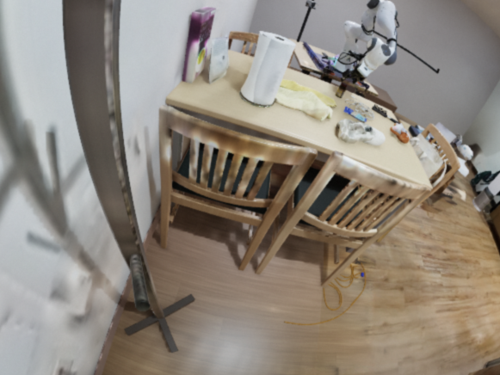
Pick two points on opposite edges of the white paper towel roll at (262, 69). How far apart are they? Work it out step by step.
True size ≈ 13.4 cm
Edges: (251, 65), (283, 76)
Size in pixels = √((283 - 251)² + (76 - 65)²) = 34 px
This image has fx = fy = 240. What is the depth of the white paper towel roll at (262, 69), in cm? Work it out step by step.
Distance = focal length × true size / size in pixels = 240 × 13.4 / 34 = 94.6 cm
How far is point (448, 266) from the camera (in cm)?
151.2
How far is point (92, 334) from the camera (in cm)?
58.0
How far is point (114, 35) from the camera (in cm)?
13.5
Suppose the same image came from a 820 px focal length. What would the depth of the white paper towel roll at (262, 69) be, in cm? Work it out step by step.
Distance = focal length × true size / size in pixels = 820 × 13.4 / 34 = 323.2 cm
